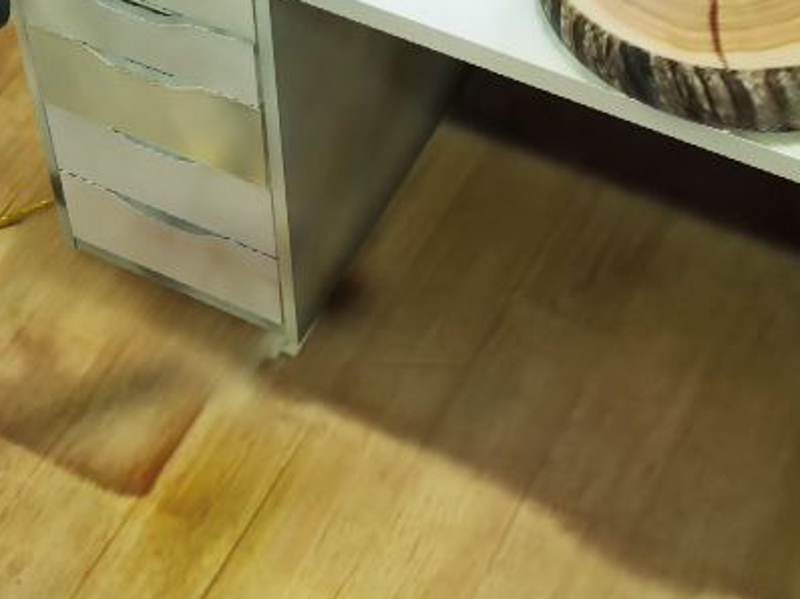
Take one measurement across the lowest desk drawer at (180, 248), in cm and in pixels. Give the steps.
True span ≈ 32.4 cm
Edges: (64, 199), (281, 291)
Span in pixels = sqrt((281 - 64)^2 + (291 - 199)^2) = 236 px
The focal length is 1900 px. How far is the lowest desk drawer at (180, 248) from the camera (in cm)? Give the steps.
Distance from the camera = focal length * true span / span in pixels = 1900 * 32.4 / 236 = 260.8 cm
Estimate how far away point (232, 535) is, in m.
2.301
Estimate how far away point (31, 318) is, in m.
2.549
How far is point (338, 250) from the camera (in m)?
2.488
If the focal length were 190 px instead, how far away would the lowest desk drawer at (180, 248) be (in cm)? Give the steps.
Distance from the camera = focal length * true span / span in pixels = 190 * 32.4 / 236 = 26.1 cm
